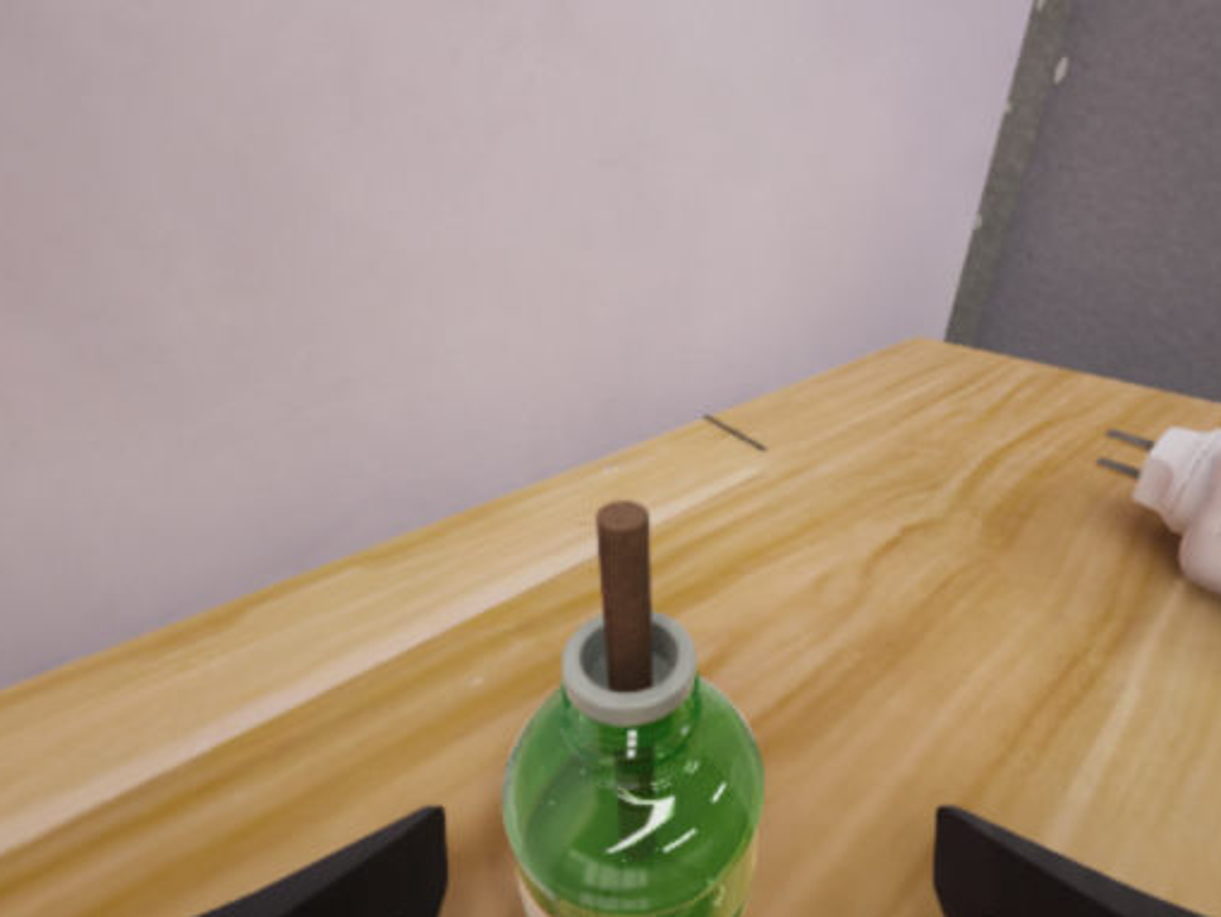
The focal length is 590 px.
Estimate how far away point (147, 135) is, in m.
0.16
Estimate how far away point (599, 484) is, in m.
0.25
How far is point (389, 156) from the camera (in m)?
0.20
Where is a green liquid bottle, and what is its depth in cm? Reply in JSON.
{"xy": [673, 824], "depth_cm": 9.0}
